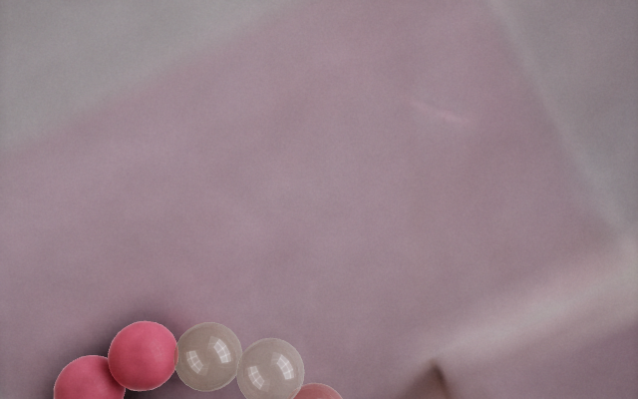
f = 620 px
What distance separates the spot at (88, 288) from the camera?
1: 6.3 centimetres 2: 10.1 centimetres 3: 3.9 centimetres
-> 2
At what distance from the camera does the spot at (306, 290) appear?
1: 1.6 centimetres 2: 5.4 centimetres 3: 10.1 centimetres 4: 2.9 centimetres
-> 3
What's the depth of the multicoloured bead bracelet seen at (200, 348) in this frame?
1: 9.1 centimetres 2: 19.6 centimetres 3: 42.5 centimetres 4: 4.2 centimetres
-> 1
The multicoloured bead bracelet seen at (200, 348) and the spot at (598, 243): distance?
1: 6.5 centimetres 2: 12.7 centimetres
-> 1
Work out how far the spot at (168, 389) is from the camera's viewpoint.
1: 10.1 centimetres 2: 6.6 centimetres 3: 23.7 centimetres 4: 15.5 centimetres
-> 1
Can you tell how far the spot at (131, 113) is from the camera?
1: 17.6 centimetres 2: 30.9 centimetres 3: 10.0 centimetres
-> 3
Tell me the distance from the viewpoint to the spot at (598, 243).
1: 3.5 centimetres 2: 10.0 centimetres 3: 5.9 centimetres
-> 2
